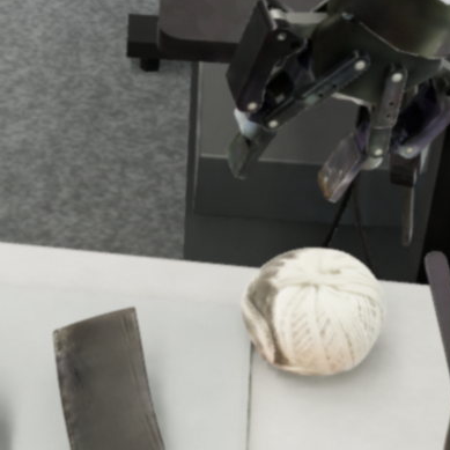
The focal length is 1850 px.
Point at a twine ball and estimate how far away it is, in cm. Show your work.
Position in the image: (325, 331)
Edges: (242, 311), (386, 311)
Apparent size = 386 - 242 = 144 px
Real size ≈ 9.4 cm
Depth = focal length · real size / apparent size = 1850 · 9.4 / 144 = 120.8 cm
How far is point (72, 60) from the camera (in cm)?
265.2
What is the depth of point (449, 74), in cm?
103.6
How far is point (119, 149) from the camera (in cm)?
251.2
